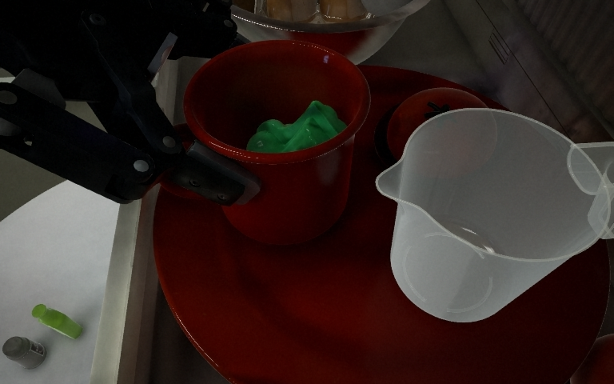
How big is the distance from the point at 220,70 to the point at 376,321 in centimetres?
15.7

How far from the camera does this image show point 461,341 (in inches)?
8.32

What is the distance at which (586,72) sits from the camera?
266 mm

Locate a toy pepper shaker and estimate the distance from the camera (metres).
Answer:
(25,354), 0.691 metres

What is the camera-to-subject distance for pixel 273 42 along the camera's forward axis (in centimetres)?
22.9

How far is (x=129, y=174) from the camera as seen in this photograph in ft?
0.51

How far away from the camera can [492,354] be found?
20.3 cm

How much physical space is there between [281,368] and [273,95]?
0.15m

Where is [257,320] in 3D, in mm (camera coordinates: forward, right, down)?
(215, -26, 67)

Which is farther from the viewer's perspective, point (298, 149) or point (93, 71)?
point (298, 149)

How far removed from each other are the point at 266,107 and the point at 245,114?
0.047ft

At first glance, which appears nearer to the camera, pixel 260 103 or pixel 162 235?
pixel 162 235

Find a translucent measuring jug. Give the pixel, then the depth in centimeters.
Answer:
(512, 172), 21.3 centimeters

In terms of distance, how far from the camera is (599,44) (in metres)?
0.25

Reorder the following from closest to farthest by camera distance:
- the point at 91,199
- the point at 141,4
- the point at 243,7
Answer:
the point at 141,4, the point at 243,7, the point at 91,199

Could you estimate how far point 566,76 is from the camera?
27.7 cm

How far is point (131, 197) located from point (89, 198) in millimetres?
881

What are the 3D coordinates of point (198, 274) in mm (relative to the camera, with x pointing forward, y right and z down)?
(224, -59, 45)

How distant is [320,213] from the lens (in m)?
0.22
